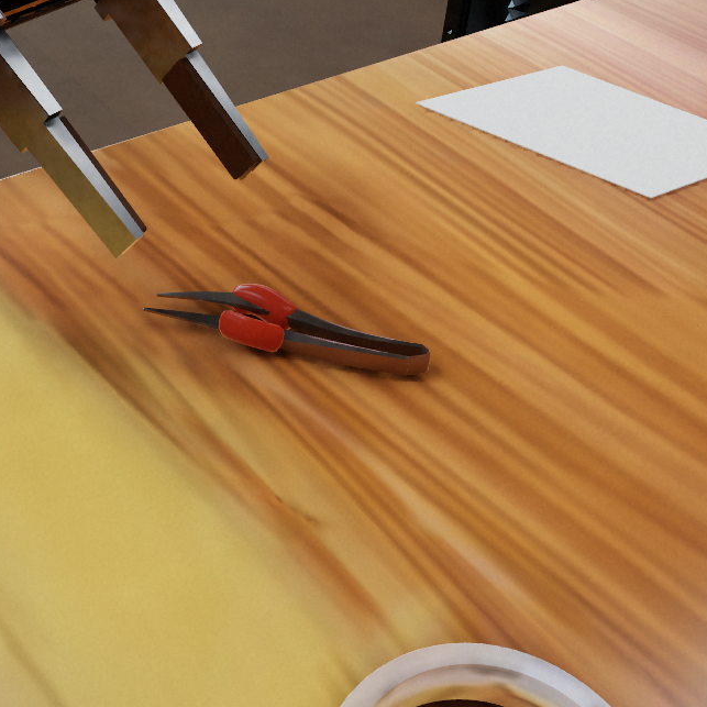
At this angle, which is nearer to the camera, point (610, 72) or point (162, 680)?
point (162, 680)

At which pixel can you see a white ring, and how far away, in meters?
(476, 673), 0.290 meters

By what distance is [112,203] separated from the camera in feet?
1.101

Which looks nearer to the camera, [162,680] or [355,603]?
[162,680]

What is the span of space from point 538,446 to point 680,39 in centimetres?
38.0

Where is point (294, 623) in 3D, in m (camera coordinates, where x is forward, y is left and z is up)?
(0.311, 0.017, -0.078)

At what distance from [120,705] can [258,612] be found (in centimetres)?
4.7

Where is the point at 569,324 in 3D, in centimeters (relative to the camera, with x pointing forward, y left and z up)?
(42.7, -8.6, 1.2)

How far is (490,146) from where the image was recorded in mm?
527

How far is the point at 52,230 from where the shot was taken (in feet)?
1.440

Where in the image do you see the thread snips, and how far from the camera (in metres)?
(335, 341), 0.399 metres

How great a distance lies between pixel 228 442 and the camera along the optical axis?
1.183 ft

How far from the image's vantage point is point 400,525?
0.342m

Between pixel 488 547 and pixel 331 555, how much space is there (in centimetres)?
5.0

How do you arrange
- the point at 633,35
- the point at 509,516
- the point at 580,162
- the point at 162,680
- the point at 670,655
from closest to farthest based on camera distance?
the point at 162,680 < the point at 670,655 < the point at 509,516 < the point at 580,162 < the point at 633,35

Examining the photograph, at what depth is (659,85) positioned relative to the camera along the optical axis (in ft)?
1.958

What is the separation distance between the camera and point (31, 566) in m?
0.316

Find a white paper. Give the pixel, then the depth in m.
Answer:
[665, 163], 0.528 m

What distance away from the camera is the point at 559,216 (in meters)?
0.486

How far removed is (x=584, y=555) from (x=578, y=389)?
77mm
